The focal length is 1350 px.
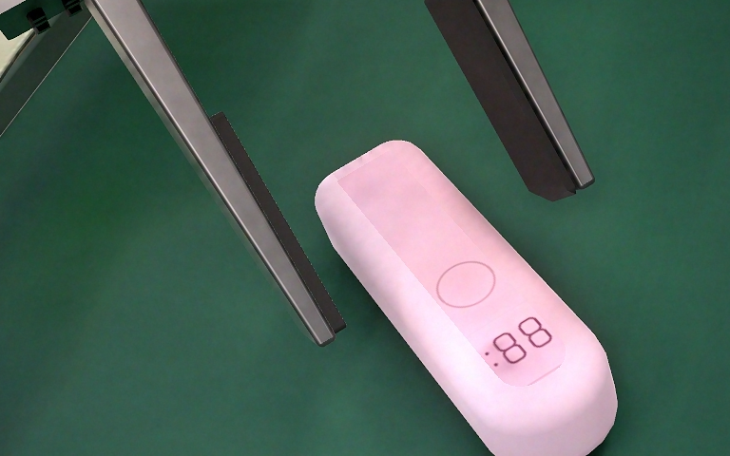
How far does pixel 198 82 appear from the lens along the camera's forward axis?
0.41 m

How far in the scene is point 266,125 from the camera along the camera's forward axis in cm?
38.7

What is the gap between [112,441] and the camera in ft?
1.06

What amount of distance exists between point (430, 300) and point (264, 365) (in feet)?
0.18

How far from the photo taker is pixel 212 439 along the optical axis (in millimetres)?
313

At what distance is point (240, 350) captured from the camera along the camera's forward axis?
0.33 meters

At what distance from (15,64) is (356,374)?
180 millimetres

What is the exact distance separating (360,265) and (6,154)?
0.510 feet

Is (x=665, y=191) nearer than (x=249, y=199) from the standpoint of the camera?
No

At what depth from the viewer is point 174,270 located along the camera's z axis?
14.04 inches

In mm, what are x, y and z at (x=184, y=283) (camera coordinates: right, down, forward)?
(-47, 15, 352)

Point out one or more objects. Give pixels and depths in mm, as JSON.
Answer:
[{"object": "case", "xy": [475, 348], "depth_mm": 276}]

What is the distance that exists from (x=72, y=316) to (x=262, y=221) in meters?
0.10

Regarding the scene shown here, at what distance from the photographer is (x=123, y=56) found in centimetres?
28.5

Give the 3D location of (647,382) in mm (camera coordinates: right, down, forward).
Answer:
(61, 33, 289)

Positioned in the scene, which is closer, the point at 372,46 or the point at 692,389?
the point at 692,389

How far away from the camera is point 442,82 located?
0.38m
